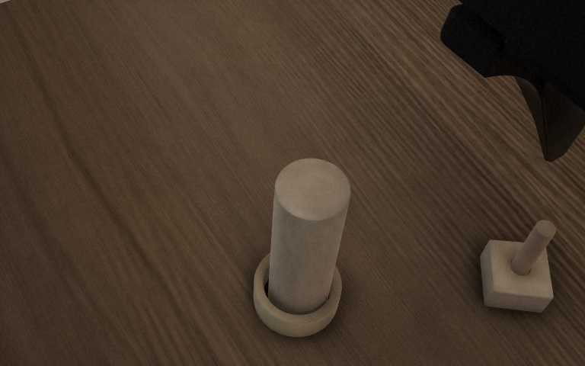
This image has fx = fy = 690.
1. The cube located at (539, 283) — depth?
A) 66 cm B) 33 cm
B
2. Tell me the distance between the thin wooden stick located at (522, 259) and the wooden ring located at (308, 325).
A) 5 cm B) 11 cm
B
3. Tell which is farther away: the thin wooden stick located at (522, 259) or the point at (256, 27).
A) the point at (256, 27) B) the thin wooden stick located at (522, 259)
A
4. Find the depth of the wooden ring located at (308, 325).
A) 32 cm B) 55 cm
A
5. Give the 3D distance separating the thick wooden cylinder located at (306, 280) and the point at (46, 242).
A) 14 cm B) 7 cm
A
